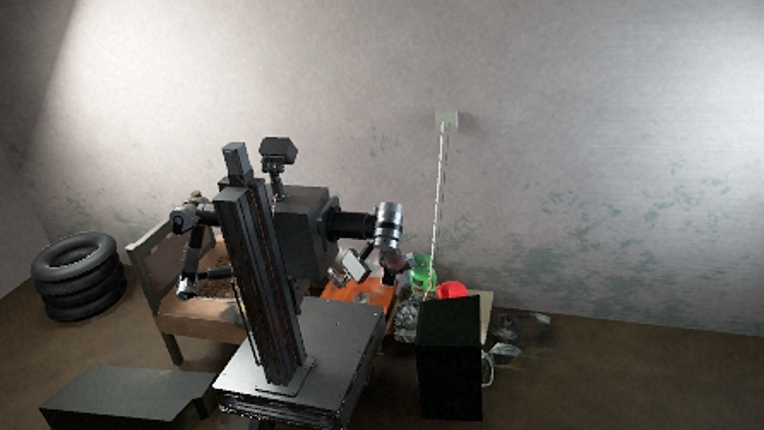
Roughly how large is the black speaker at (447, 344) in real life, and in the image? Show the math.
Actual span ≈ 49.2 cm
Endpoints: (447, 298), (449, 419)
Span in the image = √((449 − 447)² + (419 − 298)²) = 121 px
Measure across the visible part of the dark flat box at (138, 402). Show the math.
Actual span ≈ 71.6 cm
Endpoints: (49, 397), (215, 408)
Span in the image = √((215 − 49)² + (408 − 397)²) = 166 px
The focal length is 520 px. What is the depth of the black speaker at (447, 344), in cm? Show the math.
Distance = focal length × actual span ÷ span in the image = 520 × 49.2 ÷ 121 = 211.4 cm
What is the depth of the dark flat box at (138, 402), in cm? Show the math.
Distance = focal length × actual span ÷ span in the image = 520 × 71.6 ÷ 166 = 224.3 cm
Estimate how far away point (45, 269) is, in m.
2.759
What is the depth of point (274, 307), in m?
1.755
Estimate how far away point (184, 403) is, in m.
2.180
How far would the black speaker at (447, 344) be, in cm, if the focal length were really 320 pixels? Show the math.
Distance = focal length × actual span ÷ span in the image = 320 × 49.2 ÷ 121 = 130.1 cm
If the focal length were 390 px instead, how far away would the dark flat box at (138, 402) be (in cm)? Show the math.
Distance = focal length × actual span ÷ span in the image = 390 × 71.6 ÷ 166 = 168.2 cm
